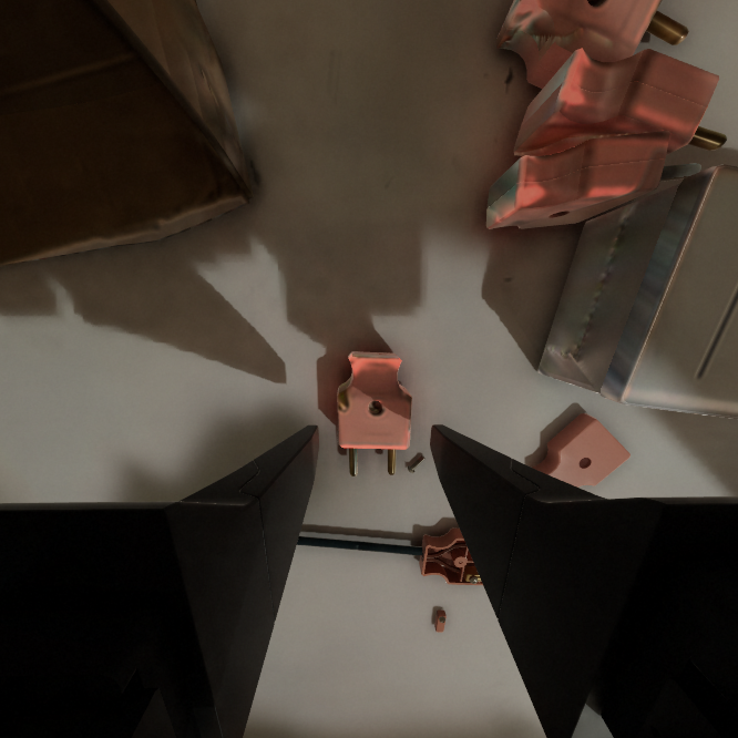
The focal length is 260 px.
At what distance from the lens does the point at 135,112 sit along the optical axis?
96 mm

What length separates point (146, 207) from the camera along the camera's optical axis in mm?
103

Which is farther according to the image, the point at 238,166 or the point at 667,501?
the point at 238,166

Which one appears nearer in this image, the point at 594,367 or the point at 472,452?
the point at 472,452

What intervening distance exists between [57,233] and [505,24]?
0.613 ft

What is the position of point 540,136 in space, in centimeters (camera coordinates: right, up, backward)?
(5.8, 8.0, -9.3)

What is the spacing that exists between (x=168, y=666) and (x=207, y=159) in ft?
0.477

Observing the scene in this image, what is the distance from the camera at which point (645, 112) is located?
80 mm

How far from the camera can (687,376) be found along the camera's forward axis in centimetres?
8.8

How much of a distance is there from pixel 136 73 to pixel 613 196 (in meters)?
0.173

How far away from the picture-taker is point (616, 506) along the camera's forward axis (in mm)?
38

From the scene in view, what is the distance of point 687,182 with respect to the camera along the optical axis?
0.262ft

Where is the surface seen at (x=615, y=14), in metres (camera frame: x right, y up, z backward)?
(0.079, 0.114, -0.089)

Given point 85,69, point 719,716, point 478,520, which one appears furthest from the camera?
point 85,69

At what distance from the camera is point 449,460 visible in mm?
87

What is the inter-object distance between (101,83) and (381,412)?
16.4 cm

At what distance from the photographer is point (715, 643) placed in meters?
0.031
